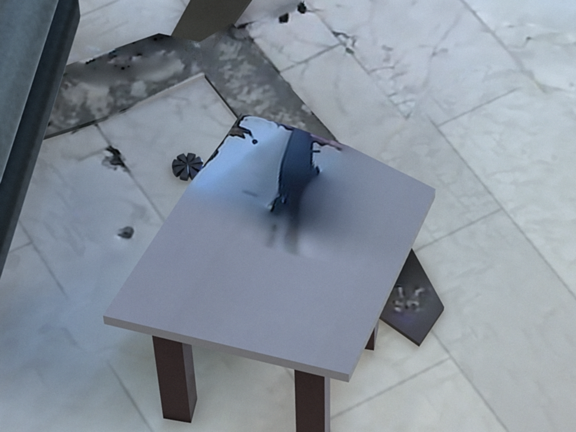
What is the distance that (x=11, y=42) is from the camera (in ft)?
6.653

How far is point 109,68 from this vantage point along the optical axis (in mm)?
2239

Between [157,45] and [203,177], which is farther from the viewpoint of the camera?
[157,45]

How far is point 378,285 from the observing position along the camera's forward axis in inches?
71.13

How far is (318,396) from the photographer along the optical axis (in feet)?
6.098

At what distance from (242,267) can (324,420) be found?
0.587 ft

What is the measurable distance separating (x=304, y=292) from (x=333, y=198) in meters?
0.107

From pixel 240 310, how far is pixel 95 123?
476 mm

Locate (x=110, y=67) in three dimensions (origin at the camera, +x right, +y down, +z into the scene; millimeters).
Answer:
(-198, -165, 2239)

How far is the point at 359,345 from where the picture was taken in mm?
1770

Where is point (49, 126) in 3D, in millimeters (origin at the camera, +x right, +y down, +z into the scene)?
(-260, -97, 2189)

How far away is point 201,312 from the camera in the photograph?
5.884 ft

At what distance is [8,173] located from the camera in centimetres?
203.2

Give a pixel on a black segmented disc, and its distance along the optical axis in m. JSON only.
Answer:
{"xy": [183, 169], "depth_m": 2.155}

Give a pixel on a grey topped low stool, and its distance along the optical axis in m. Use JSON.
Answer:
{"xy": [318, 289], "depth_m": 1.806}

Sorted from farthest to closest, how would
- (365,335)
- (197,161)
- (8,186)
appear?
(197,161), (8,186), (365,335)

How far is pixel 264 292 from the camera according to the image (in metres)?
1.804

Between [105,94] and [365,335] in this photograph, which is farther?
[105,94]

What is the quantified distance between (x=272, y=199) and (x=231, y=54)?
42.5 centimetres
